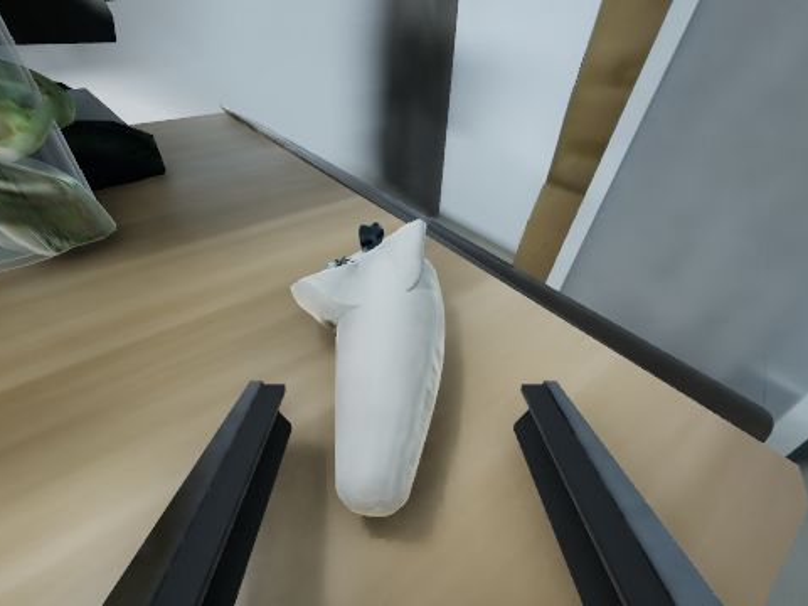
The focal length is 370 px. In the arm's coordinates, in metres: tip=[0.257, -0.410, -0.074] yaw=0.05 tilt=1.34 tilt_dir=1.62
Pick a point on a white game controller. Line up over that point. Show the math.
White game controller: at (371, 308)
Where the gripper would land: (401, 413)
Error right in the picture ≈ -0.012 m
Error up in the picture ≈ 0.018 m
Picture right, in the arm's axes = (cos(yaw), sin(yaw)) = (cos(0.05), sin(0.05)) = (0.999, 0.050)
Picture up, in the arm's axes = (-sin(yaw), cos(yaw)) = (-0.050, 0.999)
Move = error right · picture right + error up · picture up = -0.012 · (0.999, 0.050) + 0.018 · (-0.050, 0.999) = (-0.013, 0.017) m
New position = tip + move = (0.257, -0.410) + (-0.013, 0.017) = (0.244, -0.393) m
Length of the move = √((-0.013)² + 0.017²) = 0.021 m
Already lined up (within 0.02 m)? 0.021 ≥ 0.02, so no
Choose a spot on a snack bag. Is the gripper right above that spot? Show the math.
Snack bag: at (68, 217)
Where the gripper would land: (401, 413)
Error right in the picture ≈ -0.205 m
Error up in the picture ≈ 0.124 m
Picture right, in the arm's axes = (cos(yaw), sin(yaw)) = (cos(0.05), sin(0.05)) = (0.999, 0.050)
Picture up, in the arm's axes = (-sin(yaw), cos(yaw)) = (-0.050, 0.999)
Move = error right · picture right + error up · picture up = -0.205 · (0.999, 0.050) + 0.124 · (-0.050, 0.999) = (-0.211, 0.114) m
New position = tip + move = (0.257, -0.410) + (-0.211, 0.114) = (0.046, -0.296) m
Length of the move = √((-0.211)² + 0.114²) = 0.240 m
Lined up (within 0.02 m)? 0.240 ≥ 0.02, so no
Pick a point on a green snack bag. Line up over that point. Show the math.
Green snack bag: at (10, 123)
Where the gripper would land: (401, 413)
Error right in the picture ≈ -0.207 m
Error up in the picture ≈ 0.126 m
Picture right, in the arm's axes = (cos(yaw), sin(yaw)) = (cos(0.05), sin(0.05)) = (0.999, 0.050)
Picture up, in the arm's axes = (-sin(yaw), cos(yaw)) = (-0.050, 0.999)
Move = error right · picture right + error up · picture up = -0.207 · (0.999, 0.050) + 0.126 · (-0.050, 0.999) = (-0.213, 0.116) m
New position = tip + move = (0.257, -0.410) + (-0.213, 0.116) = (0.044, -0.294) m
Length of the move = √((-0.213)² + 0.116²) = 0.243 m
Already lined up (within 0.02 m)? 0.243 ≥ 0.02, so no
